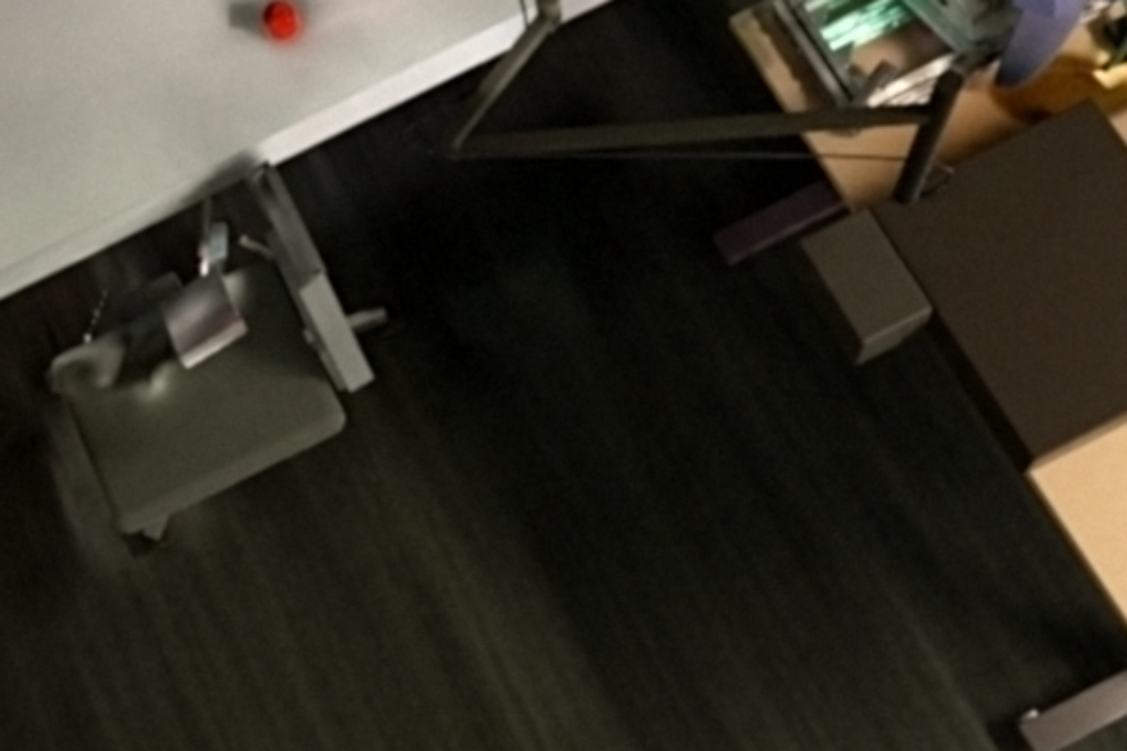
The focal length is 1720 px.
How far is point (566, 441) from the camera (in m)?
3.42
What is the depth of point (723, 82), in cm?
363.6
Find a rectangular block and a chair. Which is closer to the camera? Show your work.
Rectangular block: pixel (840, 263), depth ~ 238.8 cm
Chair: pixel (138, 398), depth ~ 281.7 cm
Comparison: 238.8 < 281.7
Closer: rectangular block
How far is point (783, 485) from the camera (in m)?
3.33
